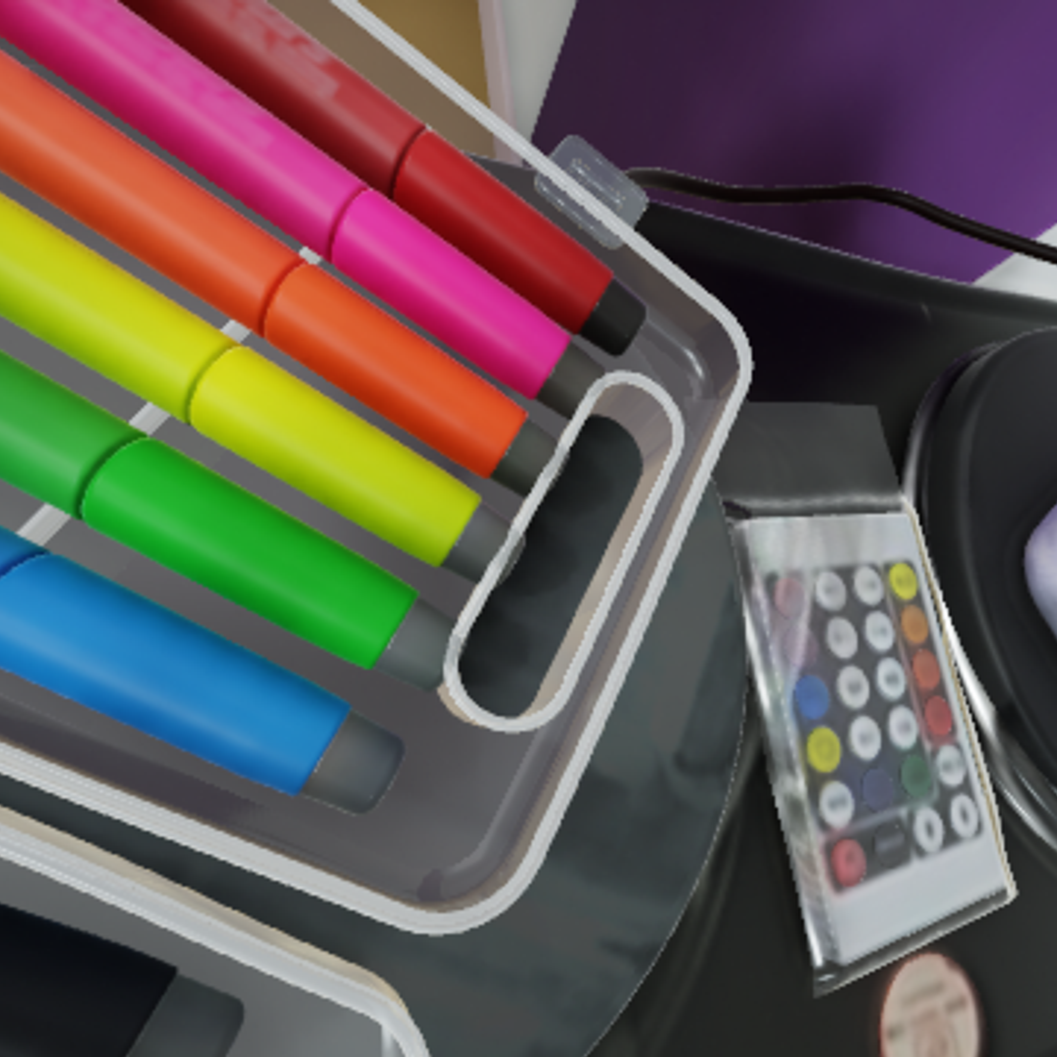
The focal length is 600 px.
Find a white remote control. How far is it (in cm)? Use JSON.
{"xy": [926, 829], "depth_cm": 11.7}
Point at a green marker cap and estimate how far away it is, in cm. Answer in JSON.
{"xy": [391, 623], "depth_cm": 6.8}
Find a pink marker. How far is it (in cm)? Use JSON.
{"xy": [77, 42], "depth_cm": 7.0}
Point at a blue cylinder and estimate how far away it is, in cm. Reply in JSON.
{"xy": [274, 723], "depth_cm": 6.1}
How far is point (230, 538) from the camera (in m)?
0.063
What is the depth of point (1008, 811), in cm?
13.8
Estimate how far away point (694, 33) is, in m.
0.708
